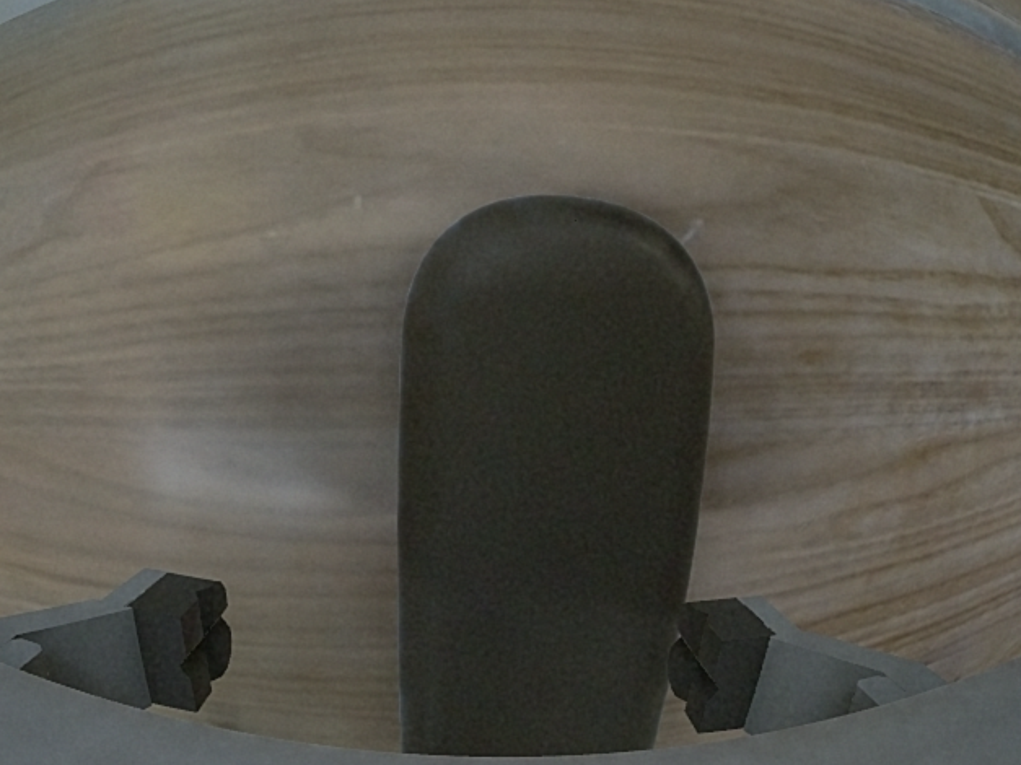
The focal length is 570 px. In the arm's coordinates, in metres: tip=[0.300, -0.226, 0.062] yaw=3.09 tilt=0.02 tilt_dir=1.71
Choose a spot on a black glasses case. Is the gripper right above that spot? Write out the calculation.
Black glasses case: at (557, 445)
Where the gripper would land: (452, 597)
Gap right in the picture: about 0.017 m
Gap up in the picture: about 0.031 m
Picture right, in the arm's axes = (cos(yaw), sin(yaw)) = (cos(3.09), sin(3.09)) = (-0.999, 0.052)
Picture up, in the arm's axes = (-sin(yaw), cos(yaw)) = (-0.052, -0.999)
Move = gap right * picture right + gap up * picture up = 0.017 * (-0.999, 0.052) + 0.031 * (-0.052, -0.999) = (-0.019, -0.030) m
Target = tip + move = (0.300, -0.226) + (-0.019, -0.030) = (0.281, -0.256) m
Distance to move = sqrt((-0.019)^2 + (-0.030)^2) = 0.036 m
Lined up (within 0.02 m)? 0.036 >= 0.02, so no
